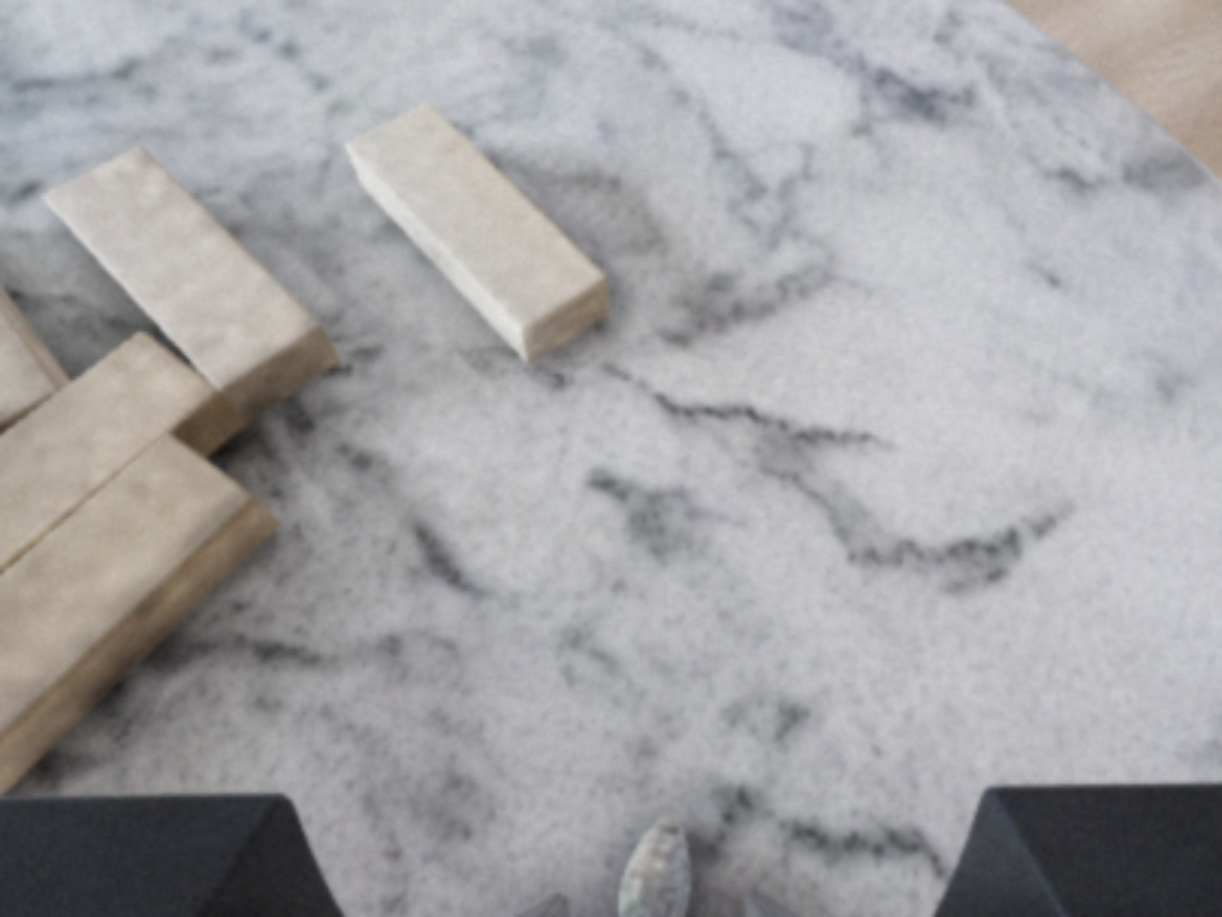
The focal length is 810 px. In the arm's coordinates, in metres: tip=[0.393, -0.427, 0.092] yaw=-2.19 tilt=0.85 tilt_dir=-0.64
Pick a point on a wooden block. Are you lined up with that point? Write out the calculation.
Wooden block: at (58, 610)
Where the gripper would land if lowered straight down: (657, 911)
Offset right in the image ≈ -0.112 m
Offset up in the image ≈ 0.053 m
Image right, in the arm's axes = (cos(yaw), sin(yaw)) = (cos(-2.19), sin(-2.19)) = (-0.580, -0.814)
Image up, in the arm's axes = (-sin(yaw), cos(yaw)) = (0.814, -0.580)
Move = offset right · image right + offset up · image up = -0.112 · (-0.580, -0.814) + 0.053 · (0.814, -0.580) = (0.108, 0.060) m
Target = tip + move = (0.393, -0.427) + (0.108, 0.060) = (0.501, -0.367) m
Length of the move = √(0.108² + 0.060²) = 0.124 m
Lined up (within 0.02 m)? 0.124 ≥ 0.02, so no
